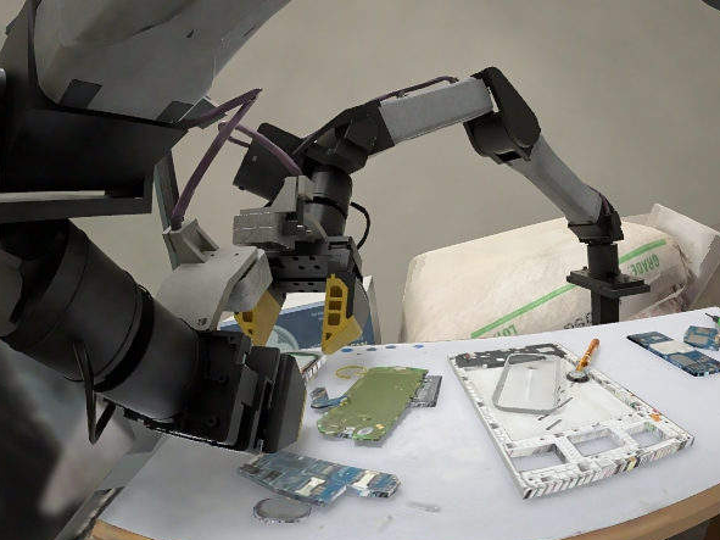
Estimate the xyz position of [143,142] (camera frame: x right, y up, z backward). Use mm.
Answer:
(-80, 47, -125)

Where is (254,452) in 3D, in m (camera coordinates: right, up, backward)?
(-0.056, -0.096, -0.189)

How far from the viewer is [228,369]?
194 mm

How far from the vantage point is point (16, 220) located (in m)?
0.098

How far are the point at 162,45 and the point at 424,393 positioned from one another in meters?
0.285

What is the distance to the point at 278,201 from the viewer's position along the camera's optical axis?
30.5cm

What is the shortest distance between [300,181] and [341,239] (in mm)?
70

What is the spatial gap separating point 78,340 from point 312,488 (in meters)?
0.138

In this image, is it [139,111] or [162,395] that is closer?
[139,111]

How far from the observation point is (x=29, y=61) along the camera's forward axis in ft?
0.253

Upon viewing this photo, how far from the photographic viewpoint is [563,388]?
277 mm

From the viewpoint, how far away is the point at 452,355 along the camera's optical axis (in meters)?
0.371

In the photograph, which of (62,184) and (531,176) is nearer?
(62,184)

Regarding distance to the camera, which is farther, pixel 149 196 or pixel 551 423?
pixel 551 423

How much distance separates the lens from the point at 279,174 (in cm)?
38.0

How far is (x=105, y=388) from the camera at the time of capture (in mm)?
146

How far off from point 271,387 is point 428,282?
2.476 feet
